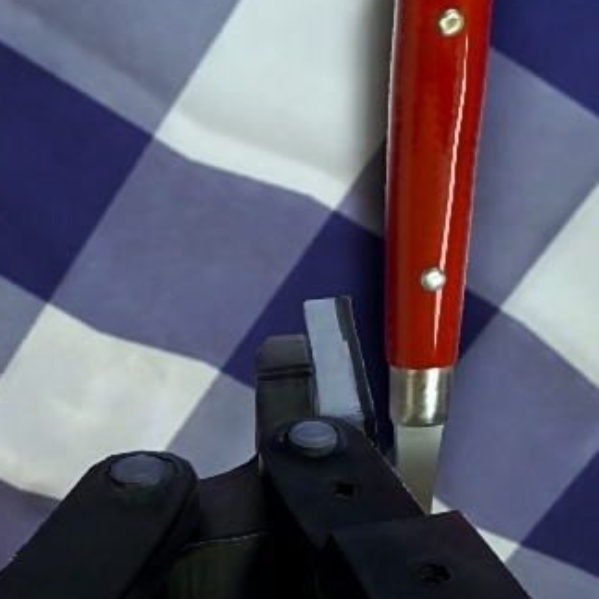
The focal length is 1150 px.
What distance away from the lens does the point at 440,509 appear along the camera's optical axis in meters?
0.262

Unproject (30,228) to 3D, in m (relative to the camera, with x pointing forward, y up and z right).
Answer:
(0.230, 0.014, -0.054)

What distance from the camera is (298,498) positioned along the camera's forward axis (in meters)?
0.113

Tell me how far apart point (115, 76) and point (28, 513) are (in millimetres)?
102

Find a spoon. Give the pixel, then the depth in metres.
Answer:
(437, 106), 0.211 metres

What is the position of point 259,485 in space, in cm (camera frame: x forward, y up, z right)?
(12.4, -2.0, -0.4)

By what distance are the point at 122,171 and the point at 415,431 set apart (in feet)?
0.268

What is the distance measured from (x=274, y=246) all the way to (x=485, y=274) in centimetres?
4.4

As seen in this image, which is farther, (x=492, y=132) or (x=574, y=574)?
(x=574, y=574)

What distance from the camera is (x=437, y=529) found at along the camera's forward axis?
10.0cm

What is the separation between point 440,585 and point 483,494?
0.565ft

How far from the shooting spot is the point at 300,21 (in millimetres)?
215

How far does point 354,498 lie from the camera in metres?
0.113

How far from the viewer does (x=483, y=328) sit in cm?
24.4

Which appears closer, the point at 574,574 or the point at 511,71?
the point at 511,71

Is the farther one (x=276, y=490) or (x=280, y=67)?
(x=280, y=67)

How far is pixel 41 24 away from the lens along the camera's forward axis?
0.700 ft

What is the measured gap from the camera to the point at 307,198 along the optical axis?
23.0 centimetres
